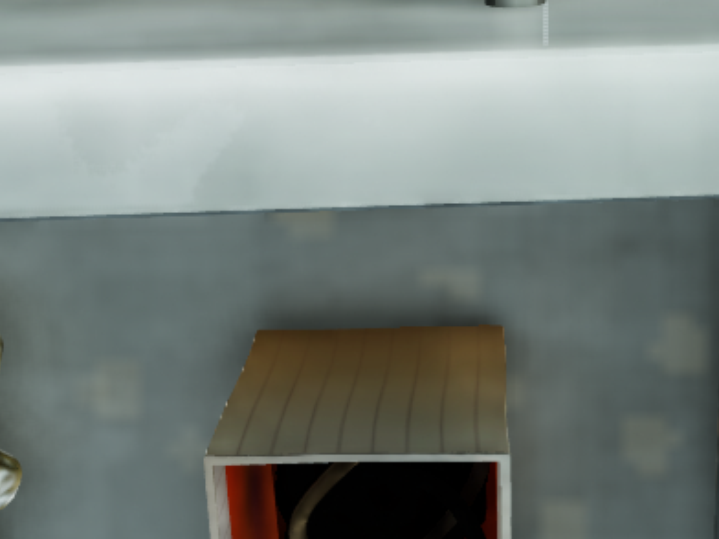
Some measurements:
Let me know the depth of point 103,329. Answer in a sentence.
Answer:
The depth is 15.5 in.
How far is point 259,316 beyond point 549,143 as seen from the camera? Tell me briefly.
Answer:
Around 8.4 in deeper.
i need the depth for point 503,499
Tell me briefly.
Answer:
Roughly 12.4 in.
How much distance separates the camera from point 33,444? Answer in a sentence.
Answer:
The depth is 15.9 in.
How far is point 259,316 to point 257,415? Answer in a sentence.
Answer:
That's roughly 2.2 in.
Compute the depth of point 257,415 in camera coordinates. Answer in a sentence.
Answer:
It's about 13.3 in away.
what depth is point 608,131 at
Answer in a sentence.
Answer:
I'd say 6.9 in.
